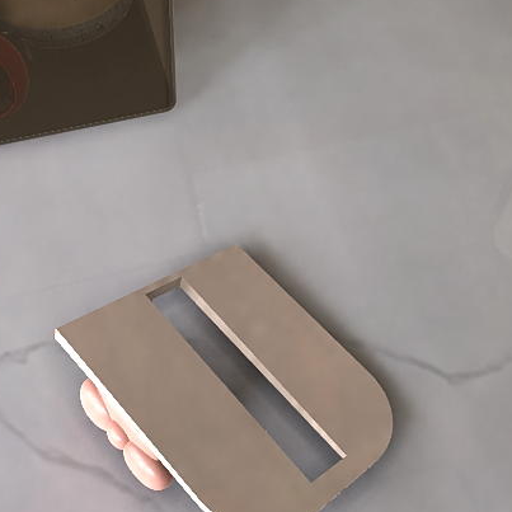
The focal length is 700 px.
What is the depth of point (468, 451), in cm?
33.8
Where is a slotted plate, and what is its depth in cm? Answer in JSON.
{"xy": [242, 470], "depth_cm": 30.4}
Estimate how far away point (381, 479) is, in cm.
33.2
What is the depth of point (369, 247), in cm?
39.5
